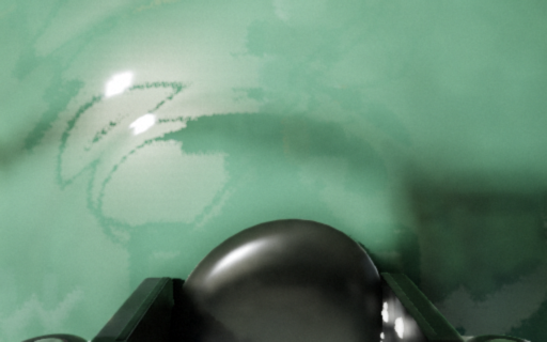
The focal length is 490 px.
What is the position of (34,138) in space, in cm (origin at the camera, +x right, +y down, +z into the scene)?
(-5.4, -0.7, 11.1)

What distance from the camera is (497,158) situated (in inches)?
4.35

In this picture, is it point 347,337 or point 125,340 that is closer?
point 125,340

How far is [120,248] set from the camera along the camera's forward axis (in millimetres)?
109

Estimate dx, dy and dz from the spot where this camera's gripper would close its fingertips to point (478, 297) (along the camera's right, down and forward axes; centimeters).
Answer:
(4.6, -0.4, 0.0)

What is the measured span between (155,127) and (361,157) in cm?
4.6

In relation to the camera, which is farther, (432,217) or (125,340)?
(432,217)

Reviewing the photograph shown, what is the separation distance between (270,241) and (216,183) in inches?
0.70

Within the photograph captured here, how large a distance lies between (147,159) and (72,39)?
0.033 meters

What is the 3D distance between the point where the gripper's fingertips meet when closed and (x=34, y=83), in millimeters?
76

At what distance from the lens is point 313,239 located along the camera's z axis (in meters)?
0.101

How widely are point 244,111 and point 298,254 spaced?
0.033 metres

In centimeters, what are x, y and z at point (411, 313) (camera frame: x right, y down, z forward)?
(2.3, 2.4, 8.2)

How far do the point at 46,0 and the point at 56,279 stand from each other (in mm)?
64

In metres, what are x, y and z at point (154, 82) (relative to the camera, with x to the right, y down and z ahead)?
(-0.026, -0.019, 0.108)

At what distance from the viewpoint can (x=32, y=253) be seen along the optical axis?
11.2cm

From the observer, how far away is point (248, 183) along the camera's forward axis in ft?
0.351

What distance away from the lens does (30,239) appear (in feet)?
0.366

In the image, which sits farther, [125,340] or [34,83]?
[34,83]

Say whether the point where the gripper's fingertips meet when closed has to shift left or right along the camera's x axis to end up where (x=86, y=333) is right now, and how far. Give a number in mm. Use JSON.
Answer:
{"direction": "left", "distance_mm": 43}

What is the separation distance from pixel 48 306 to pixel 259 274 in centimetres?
5.1

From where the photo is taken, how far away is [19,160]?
0.366 ft

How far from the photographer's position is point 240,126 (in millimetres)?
107

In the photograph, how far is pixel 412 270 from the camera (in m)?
0.109
